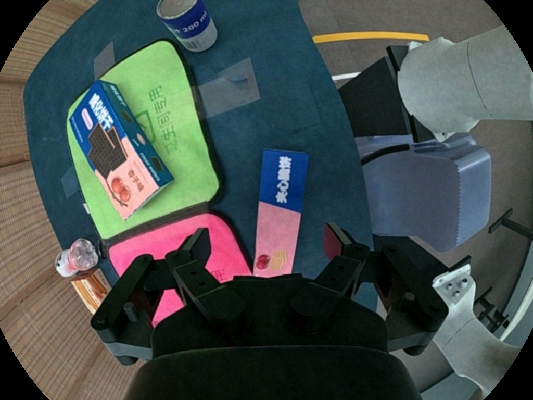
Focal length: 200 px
### how much up/down does the arm need to go, in the gripper's frame, to face the drink can at (189, 32) straight on
Give it in millimetres.
Up 215 mm

### What forward distance along the gripper's axis separates the fingertips from the drink can at (189, 32)? Give it in millimetres.
85 mm

### How far off are the gripper fingertips from the green cloth at (162, 79)? Give it in millimetres.
279 mm

### Give the up/down error between the gripper's forward axis and the spot at pixel (161, 232), measured in the wrist camera view. Give it in millimetres.
Down 70 mm

### distance left right from fingers to the drink can at (189, 32)? Give it in millimetres.
Left 93 mm

### Move the jaws to point at the spot at pixel (384, 105): how far each way? Give it in millimetres.
Right 222 mm, then up 152 mm

### How much lateral travel brings the tool tip in line with the spot at pixel (161, 232)? Give it in millimetres.
Left 177 mm

### How should I move, left or right, to get my gripper in line with the spot at pixel (201, 192)?
Left

